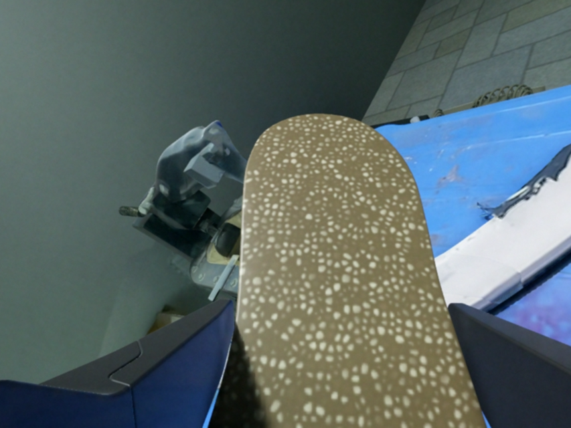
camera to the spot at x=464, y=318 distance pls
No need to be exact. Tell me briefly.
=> Roughly 4 in.
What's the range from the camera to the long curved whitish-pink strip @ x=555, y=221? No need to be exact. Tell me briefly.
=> Approximately 7 in.
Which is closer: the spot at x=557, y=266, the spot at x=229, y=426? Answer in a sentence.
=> The spot at x=229, y=426 is nearer the lens.
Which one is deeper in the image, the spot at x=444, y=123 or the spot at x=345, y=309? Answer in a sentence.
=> I think the spot at x=444, y=123.
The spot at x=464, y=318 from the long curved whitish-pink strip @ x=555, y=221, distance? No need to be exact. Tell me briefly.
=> roughly 5 in
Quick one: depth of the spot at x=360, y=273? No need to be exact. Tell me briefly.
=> 4 in, roughly.
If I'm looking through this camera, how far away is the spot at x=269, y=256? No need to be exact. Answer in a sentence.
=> I'd estimate 4 in.
